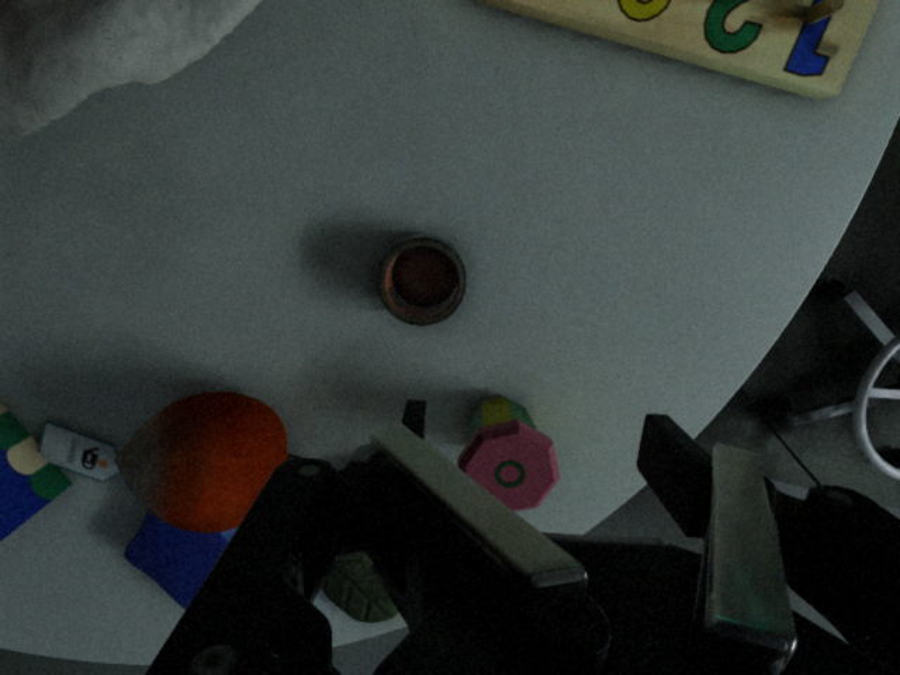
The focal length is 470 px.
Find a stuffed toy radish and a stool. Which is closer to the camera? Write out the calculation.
Stuffed toy radish: pixel (201, 480), depth ≈ 22.5 cm
Stool: pixel (875, 325), depth ≈ 123.9 cm
Compare the depths: 22.5 < 123.9
Closer to the camera: stuffed toy radish
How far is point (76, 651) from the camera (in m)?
0.348
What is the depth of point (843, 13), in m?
0.216
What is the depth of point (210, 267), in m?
0.266
